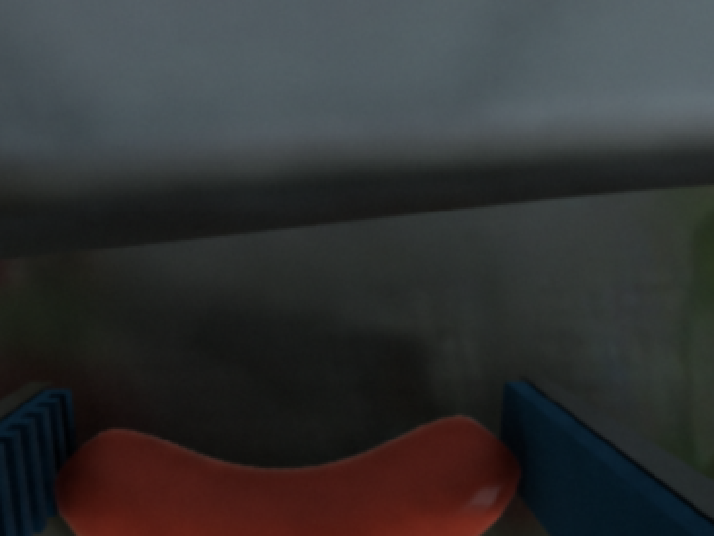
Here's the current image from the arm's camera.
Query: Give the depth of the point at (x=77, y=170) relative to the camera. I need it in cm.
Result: 12 cm.
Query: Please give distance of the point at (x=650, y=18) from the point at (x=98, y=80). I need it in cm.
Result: 9 cm.
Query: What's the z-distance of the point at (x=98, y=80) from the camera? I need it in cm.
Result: 9 cm.
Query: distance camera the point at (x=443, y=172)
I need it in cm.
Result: 14 cm.
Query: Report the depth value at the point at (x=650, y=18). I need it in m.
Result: 0.10 m.
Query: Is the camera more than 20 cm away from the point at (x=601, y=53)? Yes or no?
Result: No.
